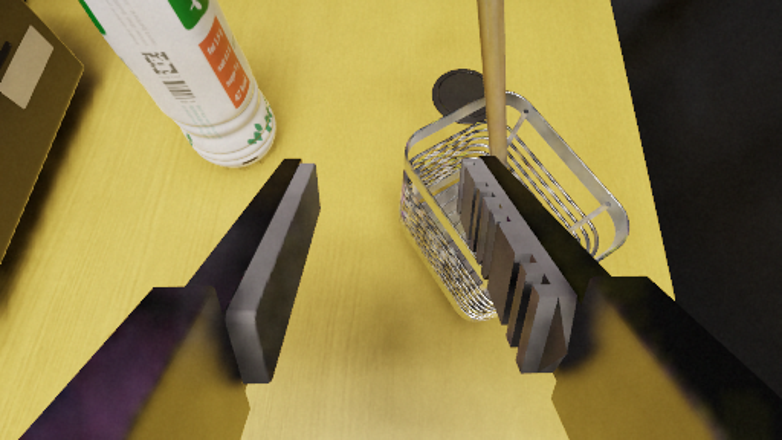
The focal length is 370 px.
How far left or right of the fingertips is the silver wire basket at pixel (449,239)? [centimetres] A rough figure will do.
Right 5 cm.
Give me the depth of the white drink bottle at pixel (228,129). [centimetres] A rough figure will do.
25 cm.
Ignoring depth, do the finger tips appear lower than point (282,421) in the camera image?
No.
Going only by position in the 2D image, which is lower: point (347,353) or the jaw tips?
Point (347,353).
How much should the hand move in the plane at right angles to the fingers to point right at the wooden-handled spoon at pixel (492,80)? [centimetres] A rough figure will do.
Right 5 cm / up 0 cm.
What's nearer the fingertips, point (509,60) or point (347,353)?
Point (347,353).
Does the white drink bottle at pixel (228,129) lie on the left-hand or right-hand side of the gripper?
Left.
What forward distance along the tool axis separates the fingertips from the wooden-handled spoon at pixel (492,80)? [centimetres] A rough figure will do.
12 cm.
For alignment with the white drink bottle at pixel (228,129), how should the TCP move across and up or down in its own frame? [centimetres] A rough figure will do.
Left 10 cm / down 4 cm.
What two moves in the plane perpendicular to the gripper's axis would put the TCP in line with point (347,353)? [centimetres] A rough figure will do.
Left 3 cm / down 17 cm.
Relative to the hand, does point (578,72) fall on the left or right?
Right.
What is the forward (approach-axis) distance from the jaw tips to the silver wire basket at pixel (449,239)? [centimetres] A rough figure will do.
15 cm.
